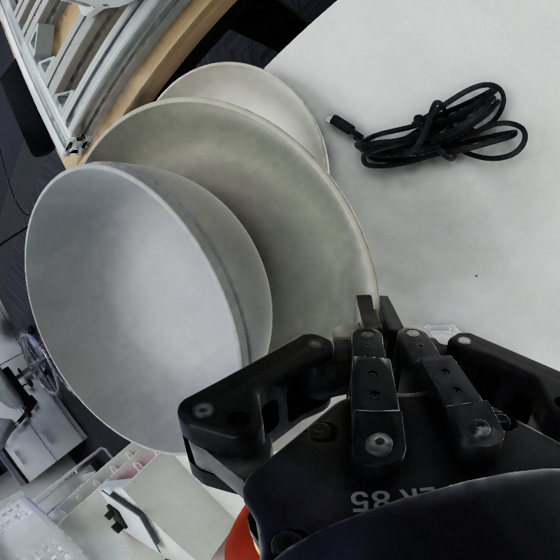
1. Distance from the end of the fingers to the grey bowl at (141, 294), please. Report lengths in millimetres. Number only.
166
